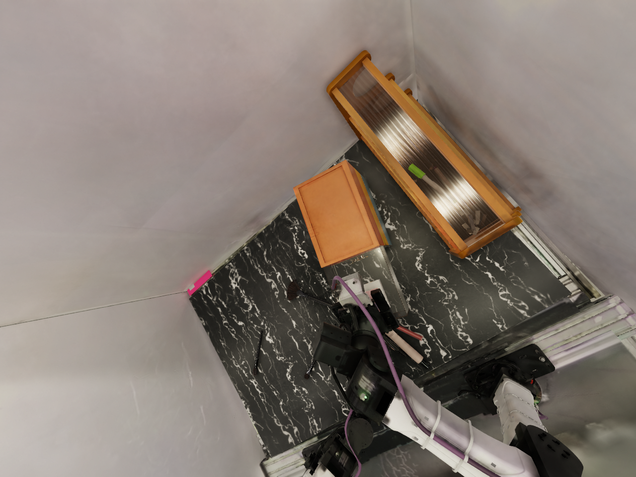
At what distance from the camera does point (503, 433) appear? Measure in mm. It's 466 mm away.
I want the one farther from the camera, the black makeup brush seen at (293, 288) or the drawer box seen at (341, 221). The black makeup brush is further.
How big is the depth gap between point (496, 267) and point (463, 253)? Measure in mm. Point (496, 267) is farther by 239 mm.
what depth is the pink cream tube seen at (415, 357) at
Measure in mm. It's about 778 mm away.
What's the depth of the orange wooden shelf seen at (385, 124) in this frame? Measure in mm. 567 mm from the camera.
